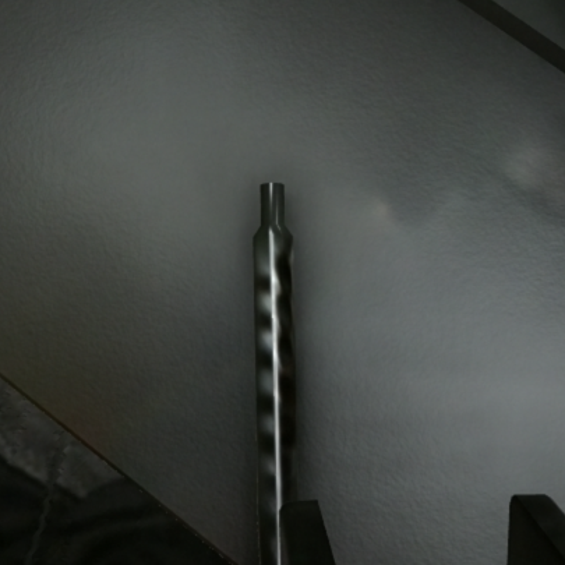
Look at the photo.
Let me know the depth of the dark spiral rod seen at (x=282, y=466).
Depth: 9.3 inches.
Which is the more faraway one, point (x=3, y=158) or point (x=25, y=402)?
The more distant is point (x=25, y=402).
What is the distance between the camera and point (x=35, y=215)?
Roughly 10.1 inches.
Estimate how far from the lens point (x=300, y=314) is.
9.8 inches or so.
please estimate depth for point (x=293, y=187)
Depth: 9.9 inches.
Distance, point (x=27, y=151) to the dark spiral rod seen at (x=282, y=466)?
The distance is about 4.2 inches.
